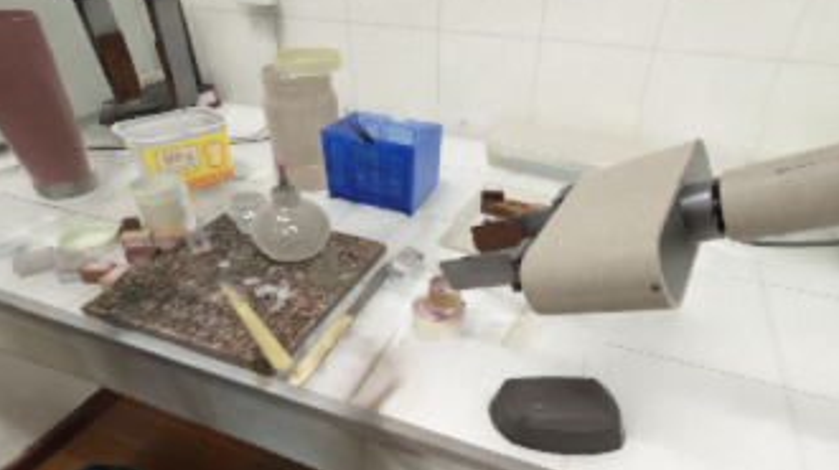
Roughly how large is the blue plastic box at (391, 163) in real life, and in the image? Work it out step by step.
Actual span ~ 15.3 cm
Opposite edges: (323, 152), (439, 171)
Span in pixels = sqrt((439 - 323)**2 + (171 - 152)**2) = 118 px
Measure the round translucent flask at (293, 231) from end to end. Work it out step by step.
Actual span ~ 7.4 cm
Opposite edges: (261, 203), (317, 251)
Span in pixels = sqrt((317 - 261)**2 + (251 - 203)**2) = 74 px
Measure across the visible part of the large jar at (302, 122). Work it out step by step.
Actual span ~ 14.1 cm
Opposite edges: (298, 76), (308, 192)
Span in pixels = sqrt((308 - 298)**2 + (192 - 76)**2) = 116 px
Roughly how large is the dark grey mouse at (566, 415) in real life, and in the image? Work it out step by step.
Actual span ~ 9.4 cm
Opposite edges: (488, 415), (622, 415)
Span in pixels = 622 - 488 = 134 px
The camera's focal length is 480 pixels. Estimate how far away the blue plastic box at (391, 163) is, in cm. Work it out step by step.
Depth = focal length * actual span / span in pixels = 480 * 15.3 / 118 = 62.2 cm
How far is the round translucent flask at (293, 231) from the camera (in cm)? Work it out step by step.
Depth = focal length * actual span / span in pixels = 480 * 7.4 / 74 = 48.0 cm
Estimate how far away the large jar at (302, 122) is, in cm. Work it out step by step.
Depth = focal length * actual span / span in pixels = 480 * 14.1 / 116 = 58.3 cm
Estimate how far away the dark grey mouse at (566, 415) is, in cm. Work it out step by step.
Depth = focal length * actual span / span in pixels = 480 * 9.4 / 134 = 33.7 cm
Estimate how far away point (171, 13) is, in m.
0.355
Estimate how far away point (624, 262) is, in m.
0.251
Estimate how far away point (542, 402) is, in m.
0.337
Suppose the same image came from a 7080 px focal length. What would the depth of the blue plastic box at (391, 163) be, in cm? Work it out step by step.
Depth = focal length * actual span / span in pixels = 7080 * 15.3 / 118 = 918.0 cm
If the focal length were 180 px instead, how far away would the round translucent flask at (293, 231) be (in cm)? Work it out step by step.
Depth = focal length * actual span / span in pixels = 180 * 7.4 / 74 = 18.0 cm
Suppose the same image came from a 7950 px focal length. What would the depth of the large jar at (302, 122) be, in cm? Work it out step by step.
Depth = focal length * actual span / span in pixels = 7950 * 14.1 / 116 = 966.3 cm
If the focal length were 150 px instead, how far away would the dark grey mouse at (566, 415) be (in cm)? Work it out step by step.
Depth = focal length * actual span / span in pixels = 150 * 9.4 / 134 = 10.5 cm
